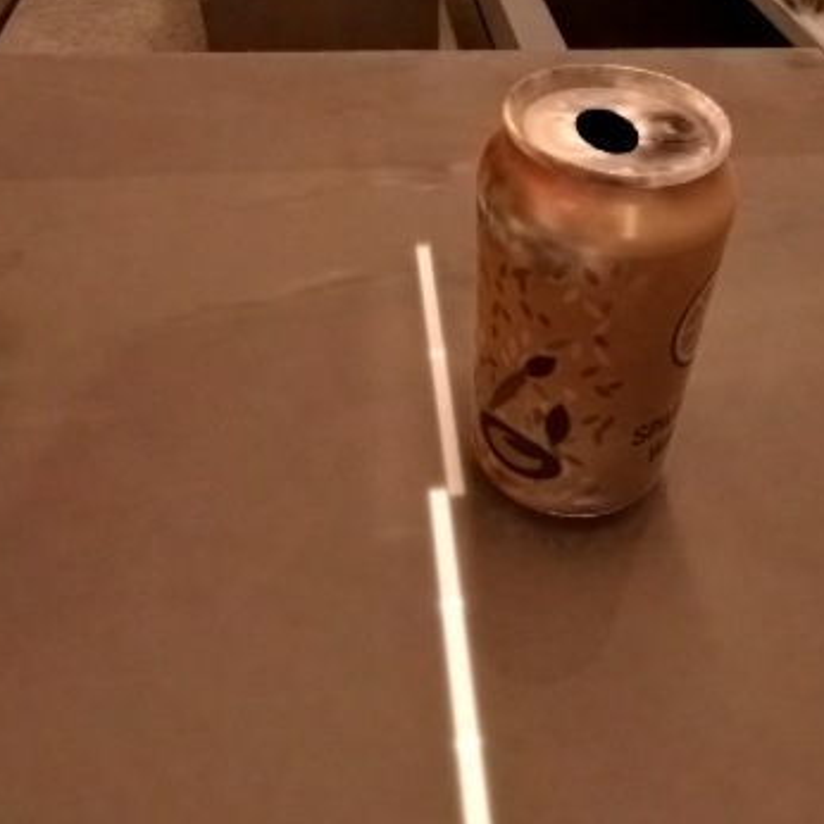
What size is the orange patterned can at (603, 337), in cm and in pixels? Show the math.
Actual span: about 12.6 cm
Edges: (600, 514), (610, 64)
Span in the image = sqrt((610 - 600)^2 + (514 - 64)^2) = 450 px
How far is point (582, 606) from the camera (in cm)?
24.2
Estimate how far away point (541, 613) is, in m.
0.24
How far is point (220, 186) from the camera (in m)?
0.38
